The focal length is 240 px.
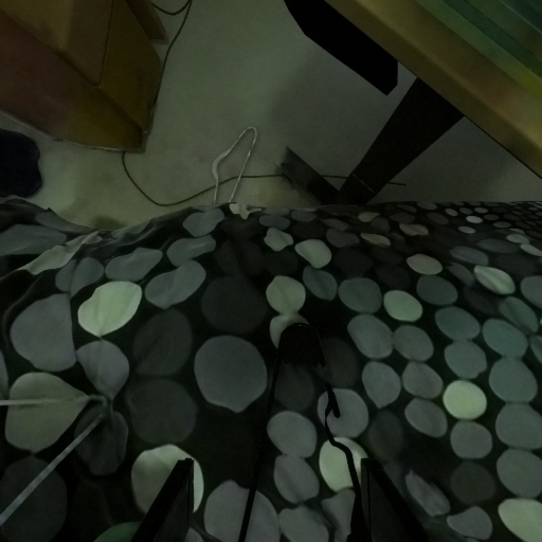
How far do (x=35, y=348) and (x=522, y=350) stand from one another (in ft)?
1.876

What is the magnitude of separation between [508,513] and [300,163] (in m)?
0.897

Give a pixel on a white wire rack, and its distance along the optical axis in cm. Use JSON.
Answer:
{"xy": [7, 515], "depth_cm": 17.9}

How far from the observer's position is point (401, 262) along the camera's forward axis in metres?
0.321

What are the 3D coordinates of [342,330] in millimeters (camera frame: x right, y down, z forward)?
(86, 72, 284)

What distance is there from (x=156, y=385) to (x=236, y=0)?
1574mm

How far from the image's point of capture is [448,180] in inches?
39.30

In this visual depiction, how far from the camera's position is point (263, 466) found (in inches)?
10.27

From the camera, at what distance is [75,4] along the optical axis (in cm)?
66.6

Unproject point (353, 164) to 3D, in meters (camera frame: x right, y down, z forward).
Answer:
(0.356, -0.462, 1.027)

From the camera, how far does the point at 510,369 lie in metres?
0.247

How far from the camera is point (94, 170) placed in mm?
1111

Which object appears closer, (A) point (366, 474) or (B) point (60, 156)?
(A) point (366, 474)

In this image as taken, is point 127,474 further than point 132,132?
No

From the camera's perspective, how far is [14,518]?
26.6 cm

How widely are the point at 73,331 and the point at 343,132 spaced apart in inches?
45.19

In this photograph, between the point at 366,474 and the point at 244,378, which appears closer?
the point at 366,474

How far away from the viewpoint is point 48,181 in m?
1.127
